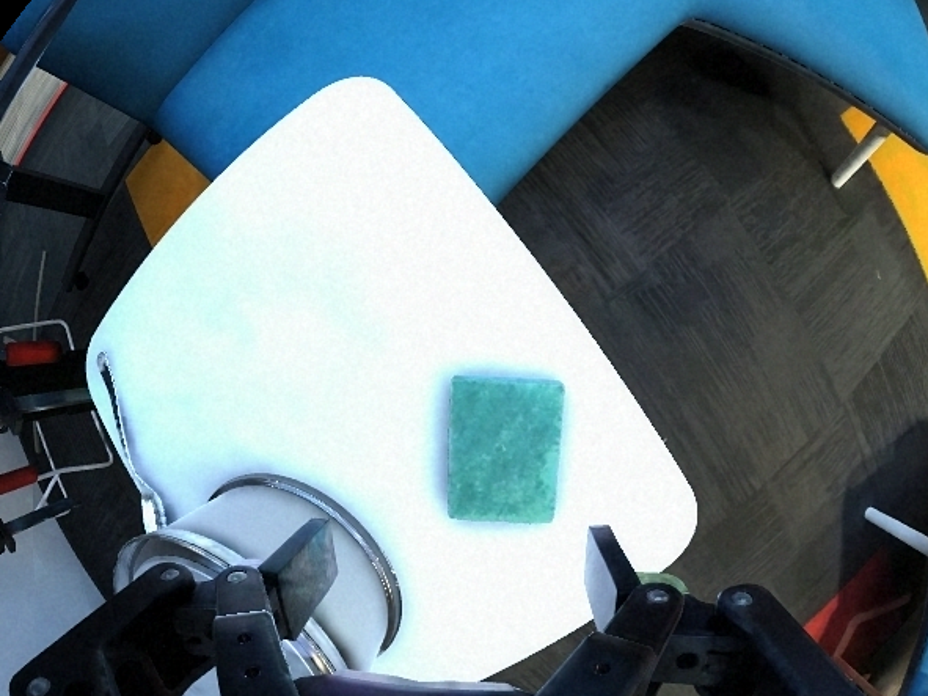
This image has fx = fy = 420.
Q: to reach the silver spoon the gripper should move how much each direction in its frame
Round it.
A: 0.27 metres to the left, 0.07 metres down, 0.11 metres forward
Q: Where is the green sponge relative to my fingertips, in my own frame? Round it.
A: 0.02 metres to the right, 0.01 metres up, 0.09 metres forward
Q: What's the left-right and up-down distance between where the gripper is pointing and the spot at pixel [250, 212]? Round it.
A: 0.15 metres to the left, 0.15 metres up
Q: Check whether the spot at pixel [660, 528] lies right of the TCP. Write 1 for yes and 0 for no.
A: 1
Q: How far must the arm move sideways so the gripper is aligned with the spot at pixel [429, 121]? Round it.
A: 0.06 metres to the left
